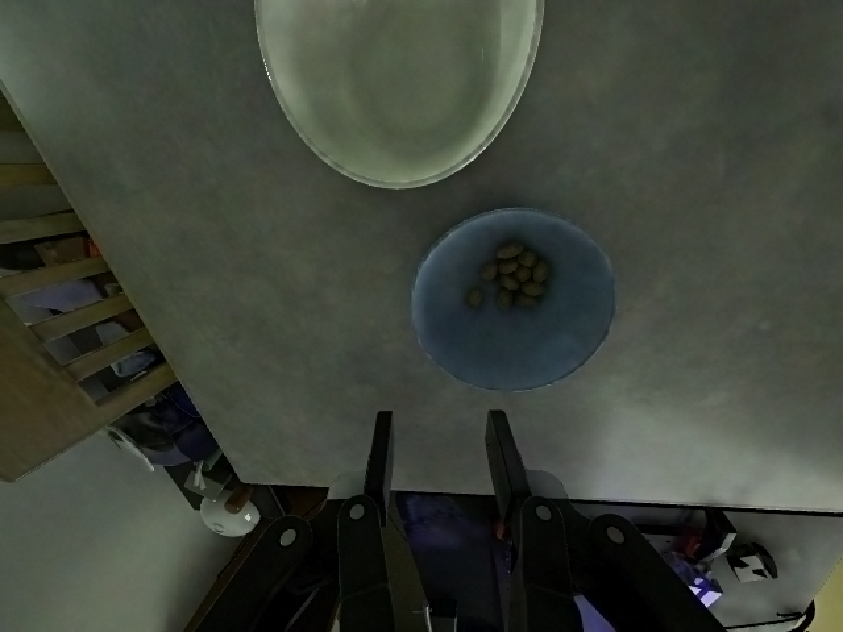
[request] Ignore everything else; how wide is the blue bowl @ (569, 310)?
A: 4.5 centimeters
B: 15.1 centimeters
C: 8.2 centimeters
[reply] B
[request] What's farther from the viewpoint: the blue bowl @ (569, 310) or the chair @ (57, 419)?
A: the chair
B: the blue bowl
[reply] A
